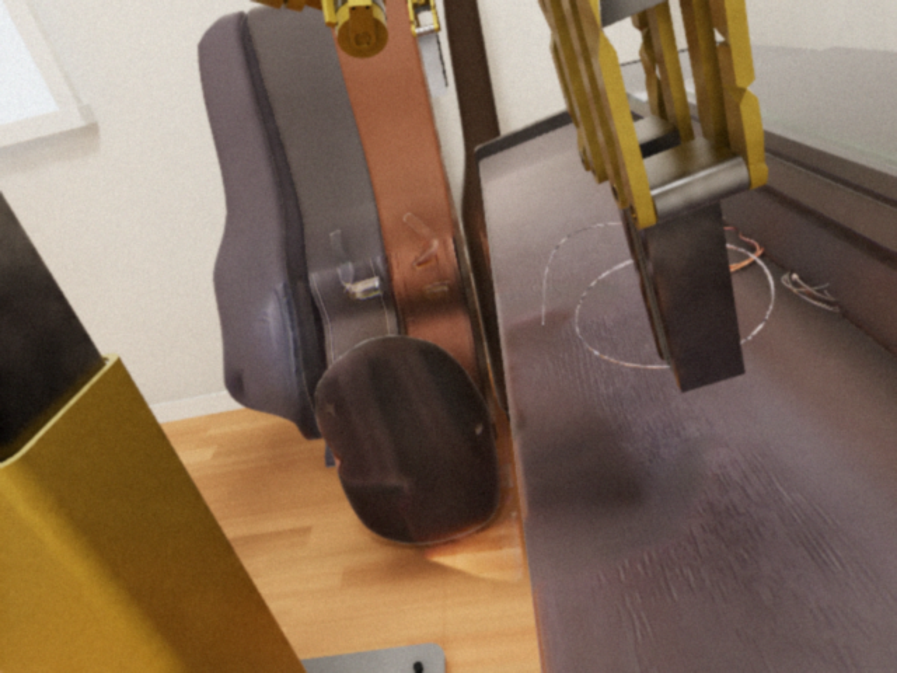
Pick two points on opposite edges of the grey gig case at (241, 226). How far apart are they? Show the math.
True span ≈ 86.3 cm
Edge pixels: (208, 28), (273, 414)
Span in the image = sqrt((273 - 208)^2 + (414 - 28)^2) = 391 px
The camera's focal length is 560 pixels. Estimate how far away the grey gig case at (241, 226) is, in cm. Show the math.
Distance = focal length * true span / span in the image = 560 * 86.3 / 391 = 123.6 cm
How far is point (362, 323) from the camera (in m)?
1.305
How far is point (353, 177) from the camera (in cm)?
129.2
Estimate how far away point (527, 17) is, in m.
1.326
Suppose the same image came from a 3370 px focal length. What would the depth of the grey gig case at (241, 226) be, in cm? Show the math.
Distance = focal length * true span / span in the image = 3370 * 86.3 / 391 = 743.8 cm
